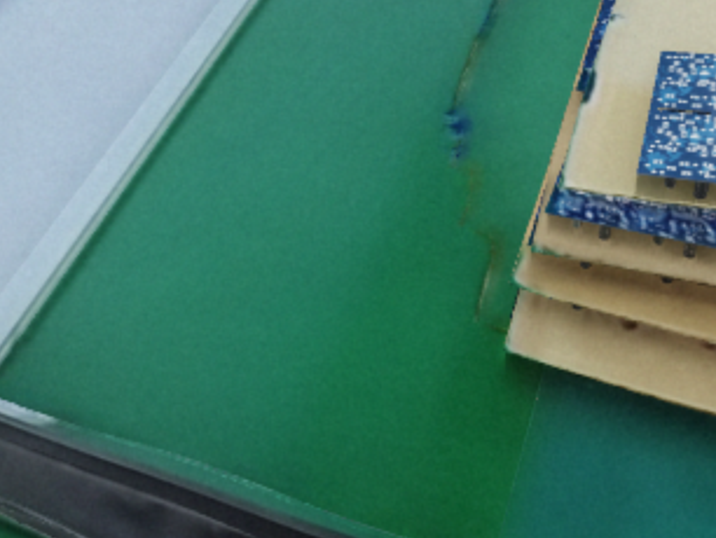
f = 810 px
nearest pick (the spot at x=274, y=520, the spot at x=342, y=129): The spot at x=274, y=520
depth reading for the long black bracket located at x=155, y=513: 19.1 in
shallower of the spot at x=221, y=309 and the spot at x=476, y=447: The spot at x=476, y=447
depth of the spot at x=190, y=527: 18.7 in
